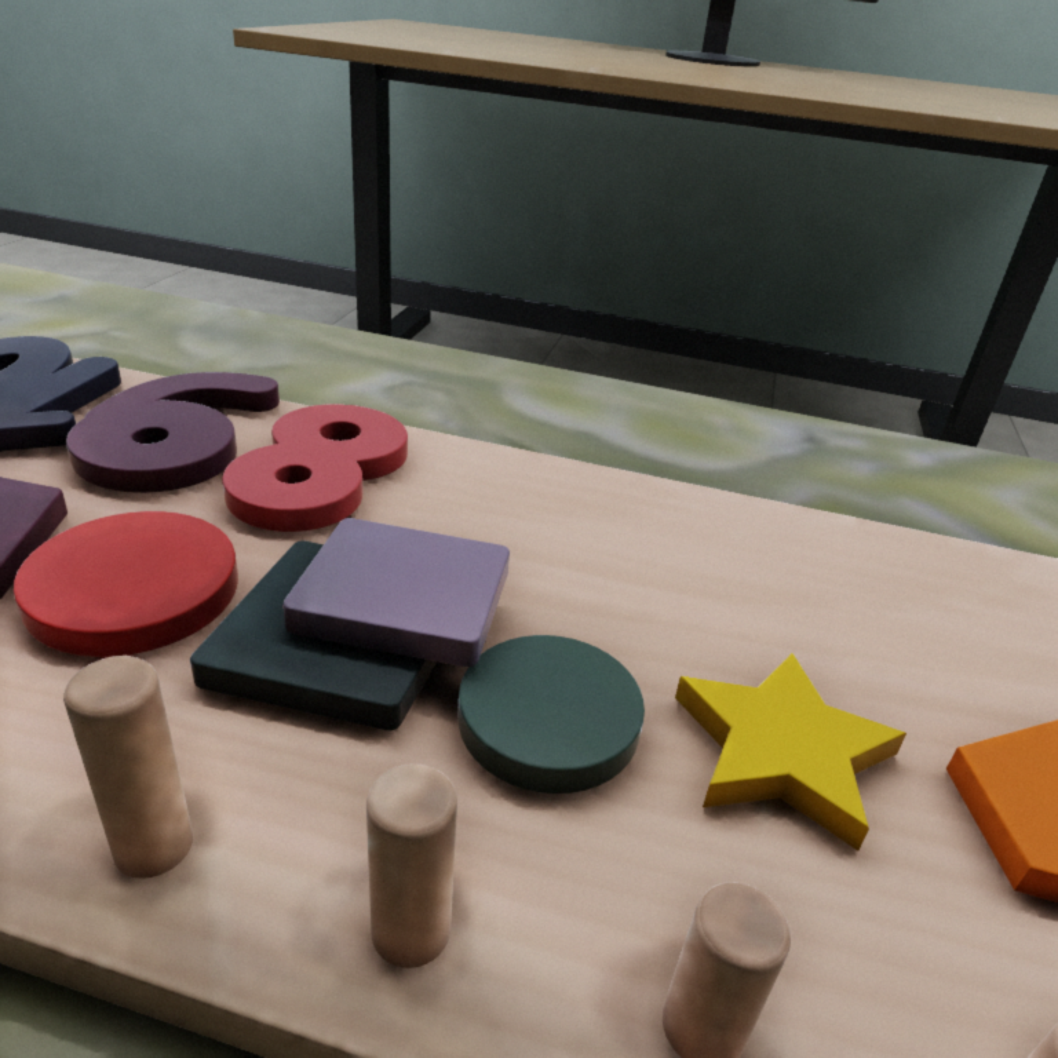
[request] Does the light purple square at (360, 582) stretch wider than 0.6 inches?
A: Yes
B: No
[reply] A
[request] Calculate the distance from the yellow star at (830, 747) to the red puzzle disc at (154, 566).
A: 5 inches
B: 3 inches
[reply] A
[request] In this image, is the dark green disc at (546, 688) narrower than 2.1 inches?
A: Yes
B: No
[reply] A
